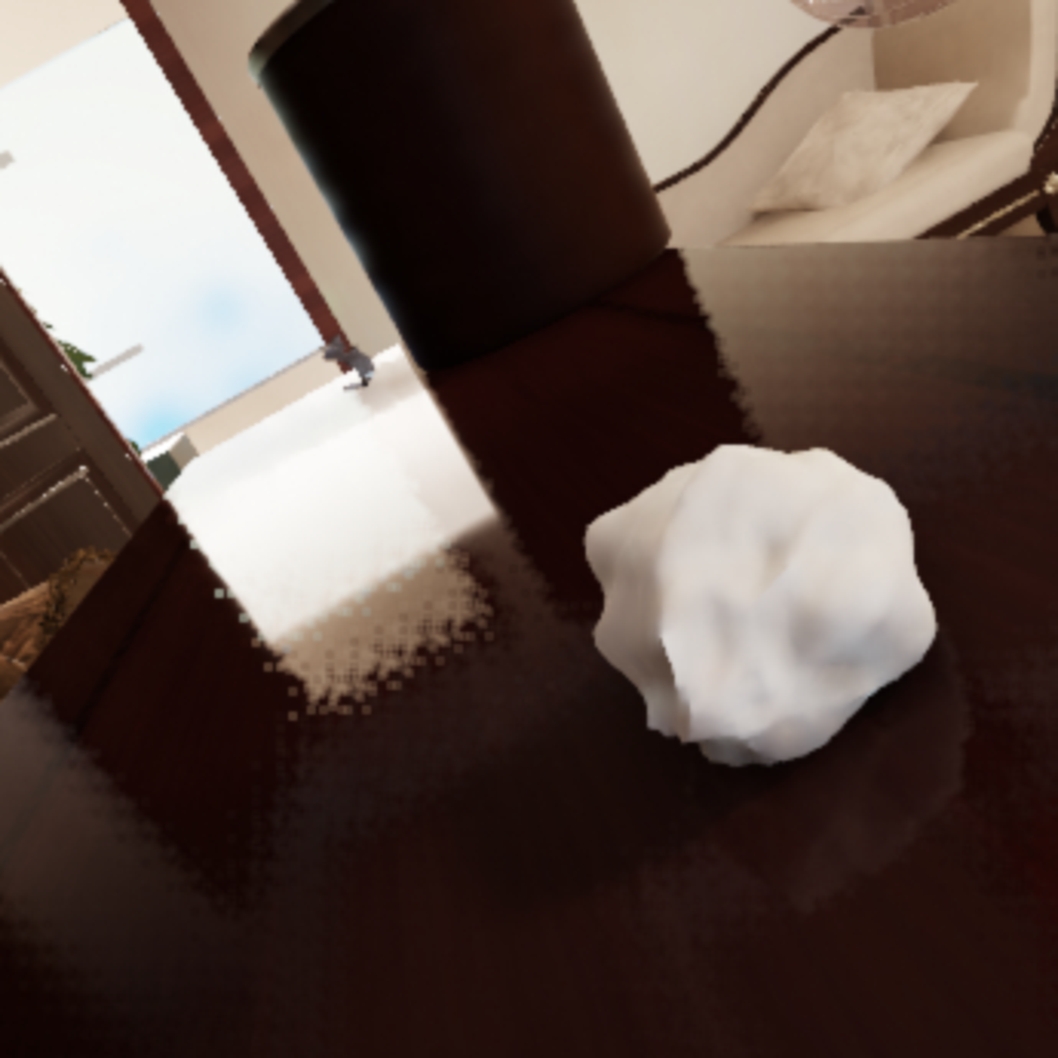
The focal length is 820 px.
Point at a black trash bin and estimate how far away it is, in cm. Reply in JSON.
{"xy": [452, 210], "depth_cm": 52.3}
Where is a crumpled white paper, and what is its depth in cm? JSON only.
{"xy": [752, 611], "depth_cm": 12.1}
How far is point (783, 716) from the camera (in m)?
0.125
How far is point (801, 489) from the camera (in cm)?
13.3
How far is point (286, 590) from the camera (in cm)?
33.5
